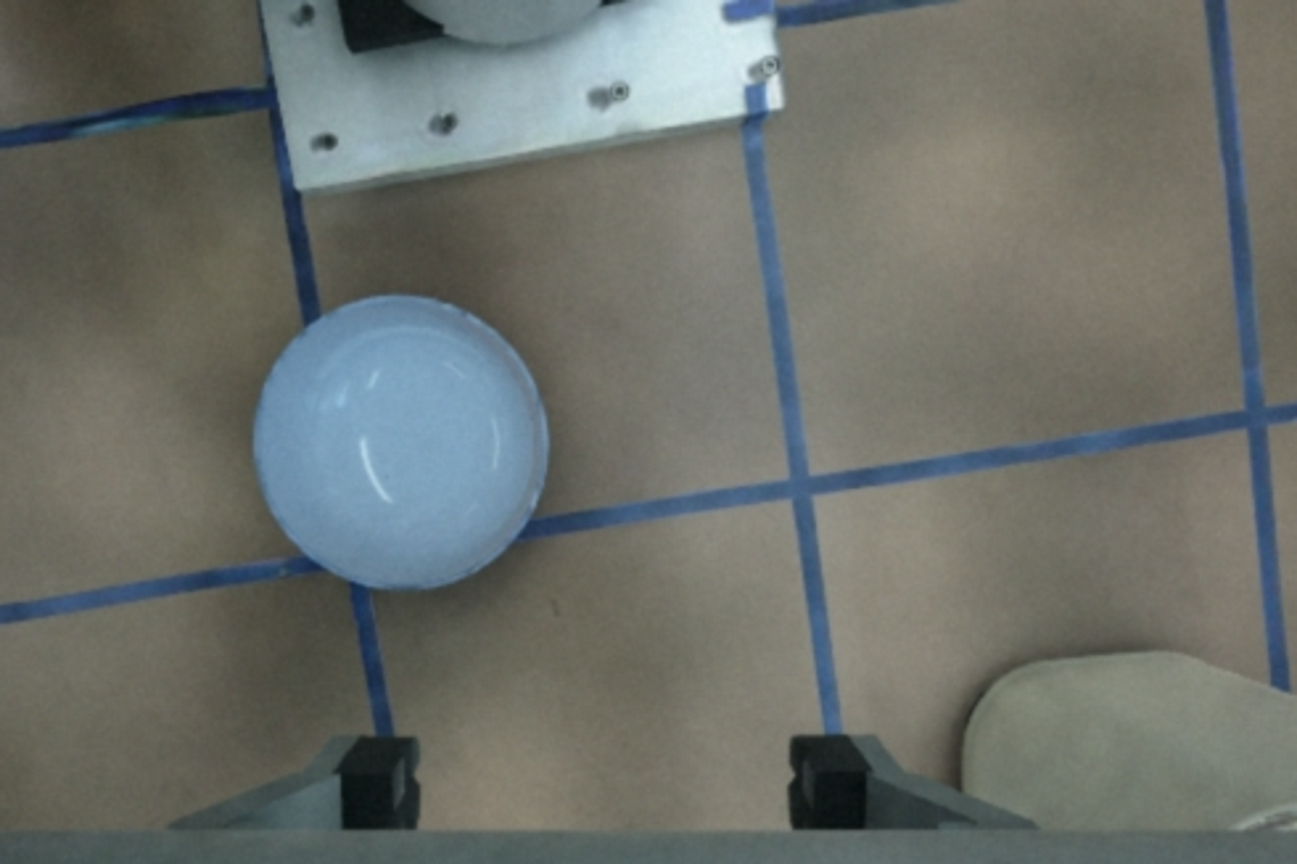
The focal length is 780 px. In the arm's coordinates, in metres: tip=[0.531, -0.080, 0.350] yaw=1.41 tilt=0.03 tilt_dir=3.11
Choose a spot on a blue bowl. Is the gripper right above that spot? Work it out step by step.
Blue bowl: at (347, 455)
Spot straight below the gripper: (610, 542)
Error right in the picture ≈ -0.135 m
Error up in the picture ≈ 0.047 m
Picture right, in the arm's axes = (cos(yaw), sin(yaw)) = (cos(1.41), sin(1.41)) = (0.160, 0.987)
Picture up, in the arm's axes = (-sin(yaw), cos(yaw)) = (-0.987, 0.160)
Move = error right * picture right + error up * picture up = -0.135 * (0.160, 0.987) + 0.047 * (-0.987, 0.160) = (-0.068, -0.126) m
Target = tip + move = (0.531, -0.080) + (-0.068, -0.126) = (0.463, -0.206) m
Distance to move = sqrt((-0.068)^2 + (-0.126)^2) = 0.143 m
Lined up (within 0.02 m)? 0.143 >= 0.02, so no
